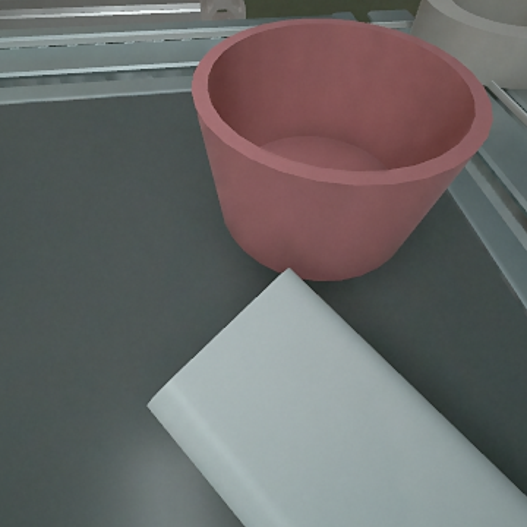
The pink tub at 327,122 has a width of 2.2 inches.
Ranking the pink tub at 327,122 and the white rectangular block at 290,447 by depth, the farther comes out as the pink tub.
